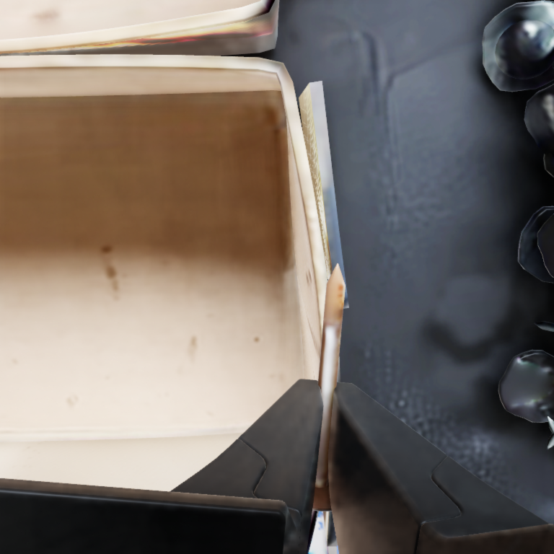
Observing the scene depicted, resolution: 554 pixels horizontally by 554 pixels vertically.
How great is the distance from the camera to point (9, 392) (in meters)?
0.21

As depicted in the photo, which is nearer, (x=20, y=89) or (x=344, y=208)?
(x=20, y=89)

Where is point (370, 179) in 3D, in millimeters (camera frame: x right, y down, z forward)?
(33, -34, 188)

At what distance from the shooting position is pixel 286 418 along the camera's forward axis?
8.3 cm

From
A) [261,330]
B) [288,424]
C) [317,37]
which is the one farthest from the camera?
[261,330]

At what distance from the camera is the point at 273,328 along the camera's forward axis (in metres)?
0.20

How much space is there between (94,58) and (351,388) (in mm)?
87

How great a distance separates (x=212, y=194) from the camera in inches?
7.34

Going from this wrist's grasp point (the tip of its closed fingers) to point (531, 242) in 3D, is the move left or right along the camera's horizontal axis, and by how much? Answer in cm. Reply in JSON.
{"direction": "right", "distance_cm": 7.7}

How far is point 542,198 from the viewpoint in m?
0.19

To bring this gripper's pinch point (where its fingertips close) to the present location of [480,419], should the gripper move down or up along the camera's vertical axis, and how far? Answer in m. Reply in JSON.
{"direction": "down", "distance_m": 0.030}

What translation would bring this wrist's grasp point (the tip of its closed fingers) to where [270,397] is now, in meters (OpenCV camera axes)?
(-0.011, 0.020, 0.099)

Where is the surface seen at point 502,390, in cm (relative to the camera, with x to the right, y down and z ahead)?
(8.2, 4.2, 19.7)

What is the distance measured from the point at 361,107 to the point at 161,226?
0.263ft

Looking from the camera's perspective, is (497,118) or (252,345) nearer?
(497,118)

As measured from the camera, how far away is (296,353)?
20.2 cm

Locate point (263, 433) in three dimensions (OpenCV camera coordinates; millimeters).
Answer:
(-2, 22, 76)

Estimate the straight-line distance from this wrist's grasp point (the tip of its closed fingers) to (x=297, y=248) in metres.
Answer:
0.07

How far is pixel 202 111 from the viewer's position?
0.18 m

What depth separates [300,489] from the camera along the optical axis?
6.0 cm

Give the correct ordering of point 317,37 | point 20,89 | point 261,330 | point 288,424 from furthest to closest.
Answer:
point 261,330 > point 317,37 > point 20,89 > point 288,424

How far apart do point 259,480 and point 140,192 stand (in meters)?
0.14

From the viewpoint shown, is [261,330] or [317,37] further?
[261,330]

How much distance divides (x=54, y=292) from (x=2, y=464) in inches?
2.70

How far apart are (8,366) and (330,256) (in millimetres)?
146

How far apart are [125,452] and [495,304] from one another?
0.15 metres

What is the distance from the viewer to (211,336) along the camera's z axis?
201 millimetres
